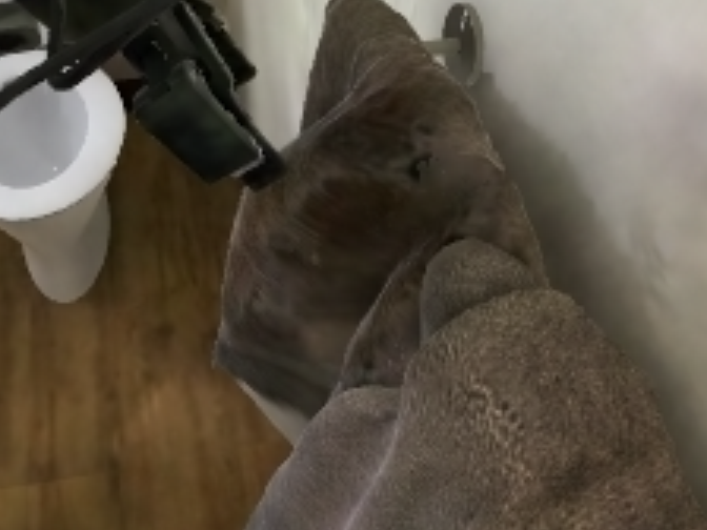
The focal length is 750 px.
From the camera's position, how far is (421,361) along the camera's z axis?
0.368 meters

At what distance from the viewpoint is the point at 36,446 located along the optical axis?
1.434 metres

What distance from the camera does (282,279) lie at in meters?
0.519

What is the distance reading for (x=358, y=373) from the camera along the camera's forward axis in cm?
47.0

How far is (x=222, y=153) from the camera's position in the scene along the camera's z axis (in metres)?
0.316

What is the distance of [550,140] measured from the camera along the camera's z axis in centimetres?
43.7

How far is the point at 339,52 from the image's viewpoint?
494 millimetres

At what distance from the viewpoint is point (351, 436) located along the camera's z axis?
1.552 feet

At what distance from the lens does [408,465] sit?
1.246 feet
